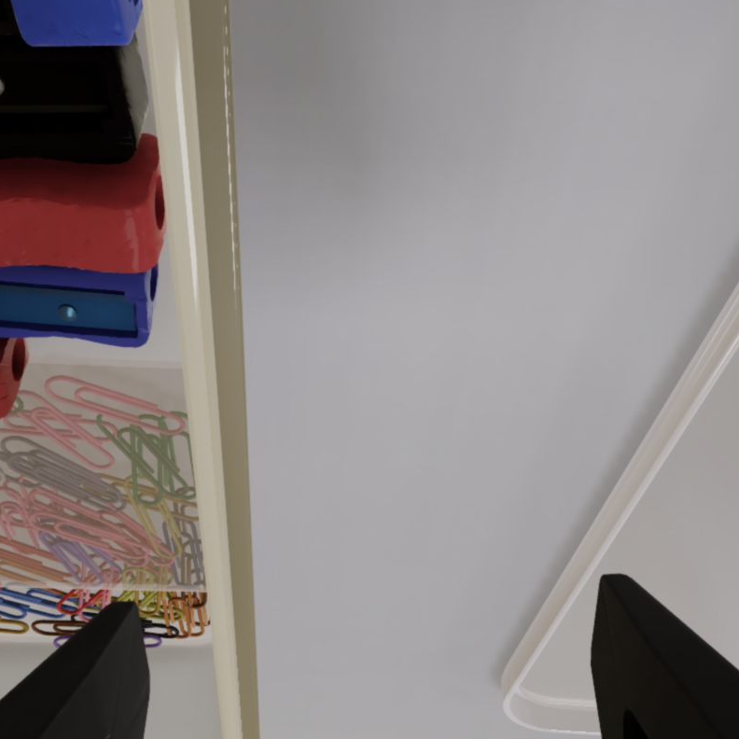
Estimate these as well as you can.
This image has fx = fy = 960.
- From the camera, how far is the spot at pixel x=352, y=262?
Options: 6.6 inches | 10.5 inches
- 6.6 inches
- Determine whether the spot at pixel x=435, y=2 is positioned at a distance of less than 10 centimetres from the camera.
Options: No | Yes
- No
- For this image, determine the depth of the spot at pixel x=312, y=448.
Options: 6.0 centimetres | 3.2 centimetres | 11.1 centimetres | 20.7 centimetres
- 20.7 centimetres
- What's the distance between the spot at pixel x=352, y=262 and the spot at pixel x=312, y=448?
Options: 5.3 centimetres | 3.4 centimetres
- 5.3 centimetres
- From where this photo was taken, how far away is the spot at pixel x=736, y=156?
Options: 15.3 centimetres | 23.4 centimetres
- 15.3 centimetres
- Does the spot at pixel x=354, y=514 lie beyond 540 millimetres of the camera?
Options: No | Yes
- No
